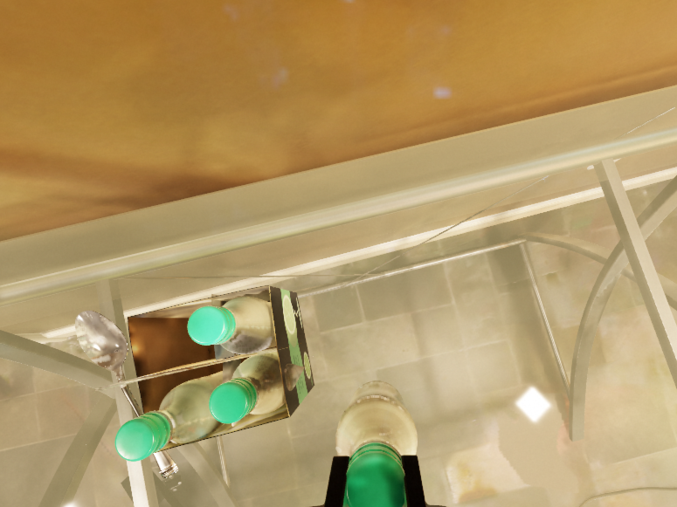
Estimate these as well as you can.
How far is the spot at pixel (184, 388) from where the picture was taken?
Answer:
Roughly 27.1 cm
Work out how far the bottle seen at (388, 419) is from the camera's viewpoint.
Answer:
Roughly 17.5 cm
What's farther from the viewpoint: the spot at pixel (120, 452) or the silver spoon seen at (100, 349)?
Answer:
The silver spoon seen at (100, 349)
Tell me how far into the scene the spot at pixel (258, 305) sits, measured from the camera.
Answer:
Roughly 28.1 cm
Camera-to-spot at pixel (197, 428) range?
Answer:
Roughly 25.7 cm
At what distance from the camera does the spot at pixel (111, 363) appear?
Answer:
Roughly 38.7 cm
Depth difference? the spot at pixel (291, 355) vs. the spot at pixel (401, 441).
Answer:
Roughly 13.5 cm
